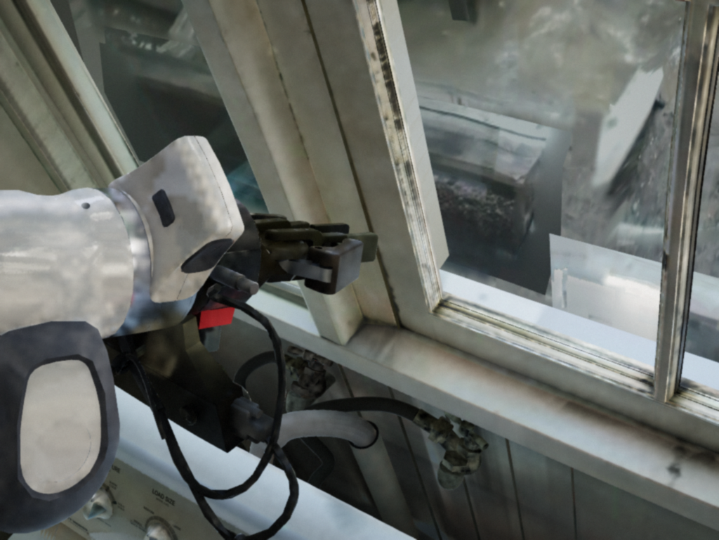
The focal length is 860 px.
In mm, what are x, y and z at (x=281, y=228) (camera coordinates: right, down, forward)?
(-56, -30, 616)

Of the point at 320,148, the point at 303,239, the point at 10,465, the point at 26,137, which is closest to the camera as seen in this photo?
the point at 10,465

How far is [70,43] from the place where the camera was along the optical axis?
103.3cm

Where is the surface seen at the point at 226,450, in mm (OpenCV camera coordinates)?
(-80, 108, 515)

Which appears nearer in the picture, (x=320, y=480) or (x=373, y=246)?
(x=373, y=246)

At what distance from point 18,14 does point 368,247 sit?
538 mm

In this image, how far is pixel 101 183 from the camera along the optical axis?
1101 millimetres

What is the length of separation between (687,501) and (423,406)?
1.095 feet

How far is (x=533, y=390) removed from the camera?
87.1 centimetres

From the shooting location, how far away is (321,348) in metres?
1.00

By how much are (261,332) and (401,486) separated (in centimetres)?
34.0

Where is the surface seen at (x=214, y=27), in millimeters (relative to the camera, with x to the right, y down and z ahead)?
(-111, -186, 659)

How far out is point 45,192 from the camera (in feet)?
3.50

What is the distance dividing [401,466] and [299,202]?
54.8 cm

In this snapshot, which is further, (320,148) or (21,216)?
(320,148)

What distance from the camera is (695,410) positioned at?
0.76 metres

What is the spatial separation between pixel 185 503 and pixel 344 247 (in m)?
0.46

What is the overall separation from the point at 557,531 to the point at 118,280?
790mm

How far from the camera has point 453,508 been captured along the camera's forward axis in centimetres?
122.6

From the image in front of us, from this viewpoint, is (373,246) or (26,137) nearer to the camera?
(373,246)

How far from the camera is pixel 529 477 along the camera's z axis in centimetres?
100.4

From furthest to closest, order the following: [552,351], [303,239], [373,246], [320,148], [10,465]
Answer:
[552,351] > [320,148] > [373,246] > [303,239] > [10,465]

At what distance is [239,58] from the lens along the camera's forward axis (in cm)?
68.3
